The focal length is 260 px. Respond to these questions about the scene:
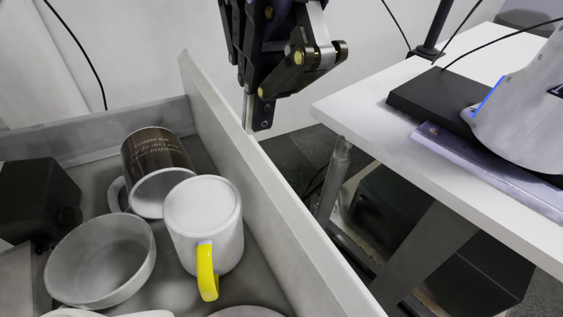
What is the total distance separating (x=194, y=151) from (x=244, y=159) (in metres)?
0.216

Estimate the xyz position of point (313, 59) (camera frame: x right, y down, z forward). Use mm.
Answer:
(15, -46, 122)

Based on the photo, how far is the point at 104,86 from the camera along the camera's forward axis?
3.186 ft

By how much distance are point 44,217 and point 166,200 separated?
140mm

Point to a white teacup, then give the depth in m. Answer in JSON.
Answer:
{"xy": [106, 254], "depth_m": 0.318}

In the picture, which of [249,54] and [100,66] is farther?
[100,66]

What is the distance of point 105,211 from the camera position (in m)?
0.368

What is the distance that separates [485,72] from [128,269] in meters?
0.865

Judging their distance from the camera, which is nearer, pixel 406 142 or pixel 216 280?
pixel 216 280

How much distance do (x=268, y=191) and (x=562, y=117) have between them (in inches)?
15.06

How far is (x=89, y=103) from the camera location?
984mm

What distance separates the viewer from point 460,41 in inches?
32.82

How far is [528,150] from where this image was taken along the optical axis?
364mm

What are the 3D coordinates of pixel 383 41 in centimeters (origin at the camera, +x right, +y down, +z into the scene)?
(60.1, -69.2, 155.5)

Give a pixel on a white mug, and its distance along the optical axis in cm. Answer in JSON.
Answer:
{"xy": [206, 238], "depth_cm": 25.2}

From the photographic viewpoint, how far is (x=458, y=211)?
0.375m

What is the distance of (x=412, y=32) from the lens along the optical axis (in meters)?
1.634

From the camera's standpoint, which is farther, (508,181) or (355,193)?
(355,193)

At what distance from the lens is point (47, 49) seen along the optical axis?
72.7cm
